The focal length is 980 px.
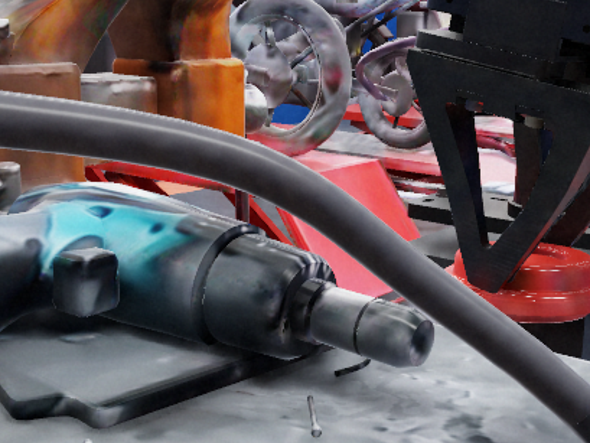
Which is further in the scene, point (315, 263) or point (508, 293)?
point (315, 263)

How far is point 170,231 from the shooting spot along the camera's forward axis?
459 millimetres

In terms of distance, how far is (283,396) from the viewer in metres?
0.43

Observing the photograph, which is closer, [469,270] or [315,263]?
[469,270]

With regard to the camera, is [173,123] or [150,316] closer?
[173,123]

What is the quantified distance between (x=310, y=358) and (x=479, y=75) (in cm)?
21.1

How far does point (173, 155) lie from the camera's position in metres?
0.14

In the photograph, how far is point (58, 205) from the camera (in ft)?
1.62

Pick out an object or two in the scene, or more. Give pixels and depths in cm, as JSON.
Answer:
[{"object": "teal cordless drill", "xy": [107, 235], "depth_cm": 47.2}]

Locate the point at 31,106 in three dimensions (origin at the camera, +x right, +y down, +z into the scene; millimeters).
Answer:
(-36, -16, 135)

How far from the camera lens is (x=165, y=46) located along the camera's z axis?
68.6cm

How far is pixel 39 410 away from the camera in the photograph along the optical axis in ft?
1.31

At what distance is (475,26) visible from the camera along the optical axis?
294 mm

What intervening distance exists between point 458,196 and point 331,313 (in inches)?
4.39

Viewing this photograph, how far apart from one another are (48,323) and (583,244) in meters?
0.31

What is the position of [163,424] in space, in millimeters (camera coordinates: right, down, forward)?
(-53, 82, 397)

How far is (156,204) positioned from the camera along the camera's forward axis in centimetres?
48.0

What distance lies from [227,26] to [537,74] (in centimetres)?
45.9
